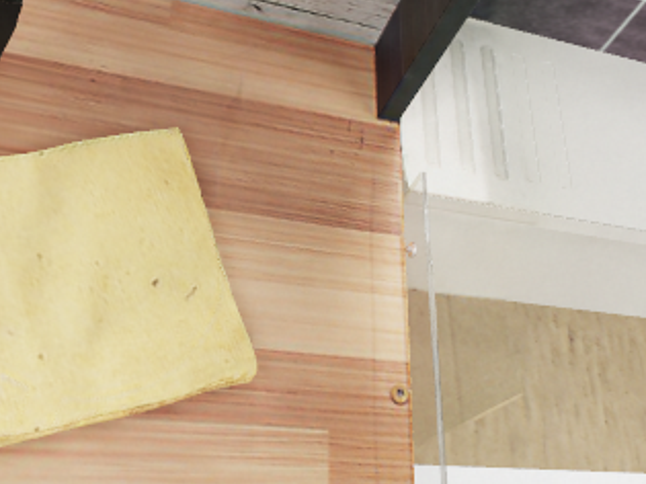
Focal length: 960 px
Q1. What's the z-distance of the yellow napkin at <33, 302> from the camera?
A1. 37.5 cm

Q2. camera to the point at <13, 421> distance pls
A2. 35.3 cm

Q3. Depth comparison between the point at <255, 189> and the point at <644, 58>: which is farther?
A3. the point at <644, 58>

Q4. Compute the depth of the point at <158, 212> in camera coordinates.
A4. 40.7 cm

